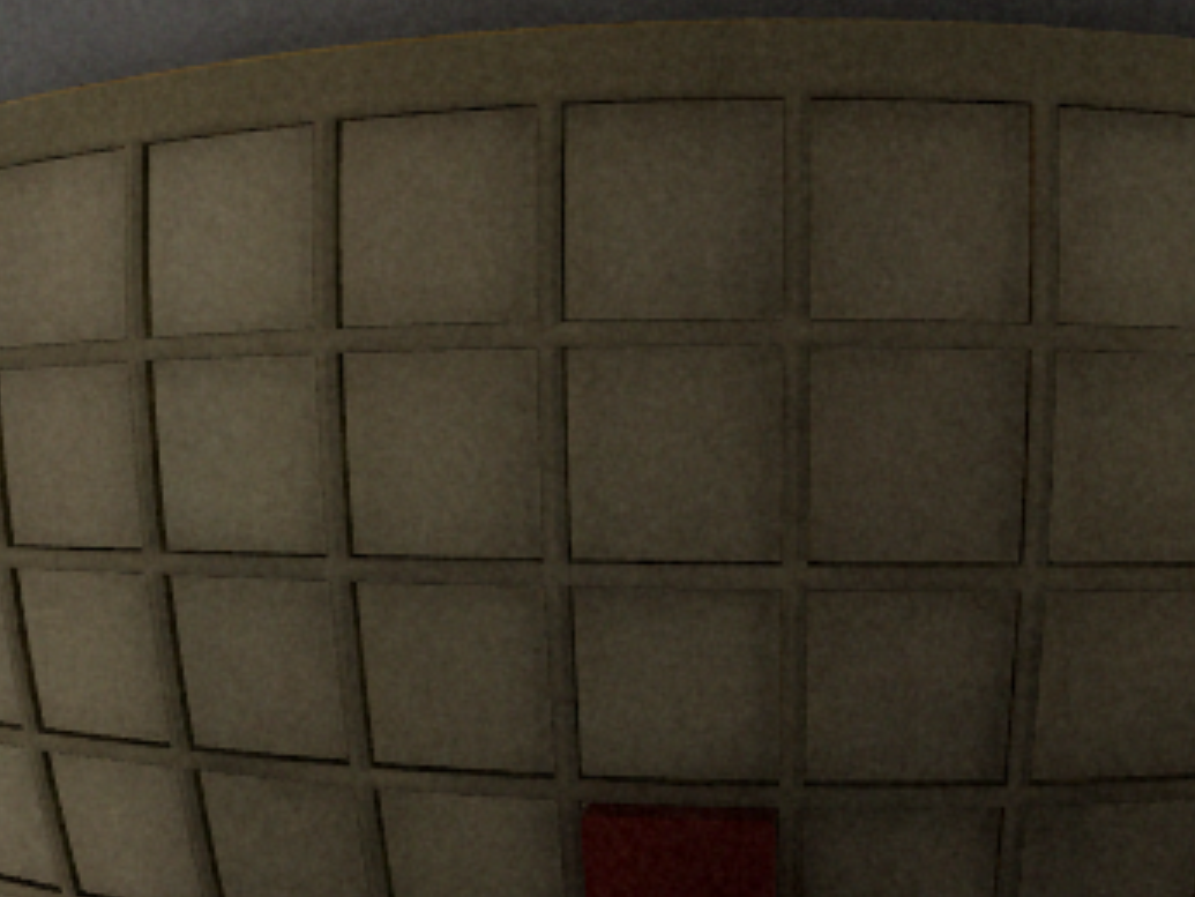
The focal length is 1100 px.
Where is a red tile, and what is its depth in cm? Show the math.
Pixel: (645, 881)
Edges: (586, 891), (775, 891)
Apparent size = 775 − 586 = 189 px
Actual size ≈ 2.5 cm
Depth = focal length × actual size / apparent size = 1100 × 2.5 / 189 = 14.6 cm
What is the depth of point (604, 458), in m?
0.134
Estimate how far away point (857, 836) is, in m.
0.142
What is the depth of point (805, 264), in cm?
12.7
